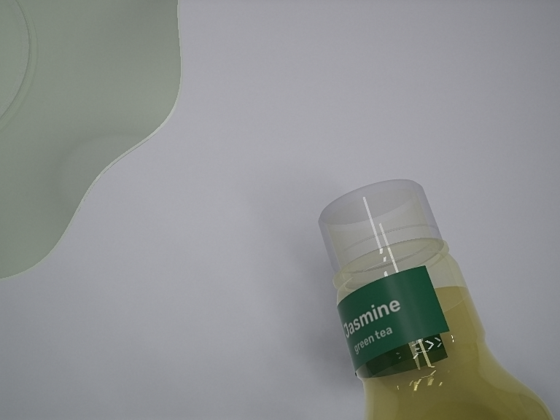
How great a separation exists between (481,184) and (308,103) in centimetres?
7.1

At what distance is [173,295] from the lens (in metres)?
0.42

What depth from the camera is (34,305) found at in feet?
1.39

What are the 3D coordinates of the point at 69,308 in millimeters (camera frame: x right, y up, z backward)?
(-75, -35, -422)

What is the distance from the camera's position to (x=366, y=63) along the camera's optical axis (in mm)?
443

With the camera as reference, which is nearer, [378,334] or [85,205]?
[378,334]

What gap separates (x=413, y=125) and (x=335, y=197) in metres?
0.04

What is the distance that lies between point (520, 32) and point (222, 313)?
15.2 centimetres

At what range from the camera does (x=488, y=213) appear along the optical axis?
1.368 feet

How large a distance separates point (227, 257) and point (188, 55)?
0.08m

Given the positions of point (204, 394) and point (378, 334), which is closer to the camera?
point (378, 334)

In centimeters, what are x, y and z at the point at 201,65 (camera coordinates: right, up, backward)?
(-3.0, 5.5, -45.0)

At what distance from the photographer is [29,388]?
0.41 meters

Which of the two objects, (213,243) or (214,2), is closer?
(213,243)

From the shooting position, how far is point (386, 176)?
0.43m

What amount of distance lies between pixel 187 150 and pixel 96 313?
0.226 ft

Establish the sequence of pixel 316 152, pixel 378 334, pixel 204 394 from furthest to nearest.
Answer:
pixel 316 152, pixel 204 394, pixel 378 334

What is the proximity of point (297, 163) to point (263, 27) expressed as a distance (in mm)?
58

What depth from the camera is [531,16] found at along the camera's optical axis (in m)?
0.44

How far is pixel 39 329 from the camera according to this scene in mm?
421

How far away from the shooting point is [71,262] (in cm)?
42.8

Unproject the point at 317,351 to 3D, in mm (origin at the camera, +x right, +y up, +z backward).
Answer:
(13, -48, -407)

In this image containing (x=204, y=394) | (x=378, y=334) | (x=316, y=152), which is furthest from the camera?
(x=316, y=152)
